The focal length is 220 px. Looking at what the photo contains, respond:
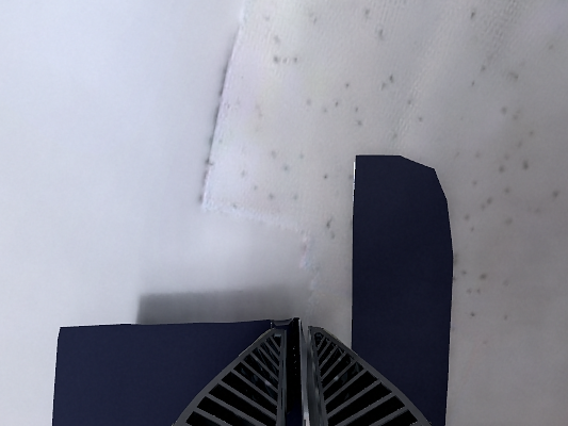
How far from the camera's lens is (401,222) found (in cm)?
11.7

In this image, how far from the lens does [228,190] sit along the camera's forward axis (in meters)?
0.12

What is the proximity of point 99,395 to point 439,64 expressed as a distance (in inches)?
8.66

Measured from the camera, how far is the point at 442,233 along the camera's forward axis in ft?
0.38

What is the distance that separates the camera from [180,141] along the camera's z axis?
12.0 cm

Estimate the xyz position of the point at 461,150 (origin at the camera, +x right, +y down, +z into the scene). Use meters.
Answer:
(0.096, -0.033, 0.114)

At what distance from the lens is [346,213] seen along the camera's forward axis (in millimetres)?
120

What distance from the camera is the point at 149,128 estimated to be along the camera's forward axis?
119 millimetres

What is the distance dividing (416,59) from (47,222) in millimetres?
218

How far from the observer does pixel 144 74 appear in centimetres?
11.6

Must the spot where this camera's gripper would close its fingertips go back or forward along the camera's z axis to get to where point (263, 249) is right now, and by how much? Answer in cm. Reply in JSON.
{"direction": "forward", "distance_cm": 4.1}

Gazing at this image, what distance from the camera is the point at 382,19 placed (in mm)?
109

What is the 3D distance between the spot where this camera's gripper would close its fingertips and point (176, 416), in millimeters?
50

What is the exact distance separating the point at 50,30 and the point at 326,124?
14.9 cm

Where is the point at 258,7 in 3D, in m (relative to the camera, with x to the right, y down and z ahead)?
(-0.012, -0.103, 0.111)

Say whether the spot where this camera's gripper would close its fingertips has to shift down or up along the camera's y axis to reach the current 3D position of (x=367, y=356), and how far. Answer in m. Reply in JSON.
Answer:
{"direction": "down", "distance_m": 0.028}

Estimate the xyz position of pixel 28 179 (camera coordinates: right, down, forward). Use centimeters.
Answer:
(-14.0, -1.8, 12.5)

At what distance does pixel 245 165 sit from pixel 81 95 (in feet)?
0.31

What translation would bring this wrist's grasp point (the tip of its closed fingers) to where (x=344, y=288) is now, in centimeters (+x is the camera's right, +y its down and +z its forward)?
(3.6, -1.2, 4.2)

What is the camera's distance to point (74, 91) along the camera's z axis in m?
0.12

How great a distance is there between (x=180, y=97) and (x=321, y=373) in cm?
13.6

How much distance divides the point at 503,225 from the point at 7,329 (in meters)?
0.29
